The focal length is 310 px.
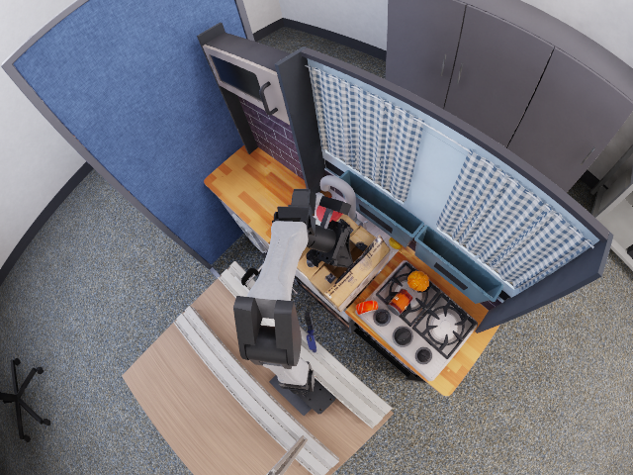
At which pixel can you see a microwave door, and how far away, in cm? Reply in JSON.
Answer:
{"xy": [265, 81], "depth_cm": 64.3}

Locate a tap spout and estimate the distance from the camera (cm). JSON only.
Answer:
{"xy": [345, 190], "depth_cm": 78.9}

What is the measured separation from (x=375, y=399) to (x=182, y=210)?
981mm

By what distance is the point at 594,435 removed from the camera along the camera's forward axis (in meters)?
0.912

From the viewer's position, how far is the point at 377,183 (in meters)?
0.779

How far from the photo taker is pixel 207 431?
2.488 ft

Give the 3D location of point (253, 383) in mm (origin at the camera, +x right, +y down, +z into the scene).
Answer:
(-175, 406, 782)

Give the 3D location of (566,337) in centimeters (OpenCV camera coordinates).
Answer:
(130.2, 52.3, 118.2)

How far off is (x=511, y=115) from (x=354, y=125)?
1157mm

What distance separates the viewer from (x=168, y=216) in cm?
112.3

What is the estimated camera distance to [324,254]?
0.733 metres

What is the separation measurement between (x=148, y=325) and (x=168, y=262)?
0.375m

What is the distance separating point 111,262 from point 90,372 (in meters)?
0.715

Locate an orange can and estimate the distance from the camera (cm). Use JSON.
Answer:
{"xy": [401, 300], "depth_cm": 79.7}

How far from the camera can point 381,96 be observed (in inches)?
21.16

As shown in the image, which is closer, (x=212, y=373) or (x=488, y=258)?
(x=488, y=258)

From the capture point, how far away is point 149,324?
4.870ft

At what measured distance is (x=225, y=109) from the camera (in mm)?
1014

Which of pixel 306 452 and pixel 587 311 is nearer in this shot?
pixel 306 452

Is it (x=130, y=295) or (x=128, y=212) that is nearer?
(x=130, y=295)
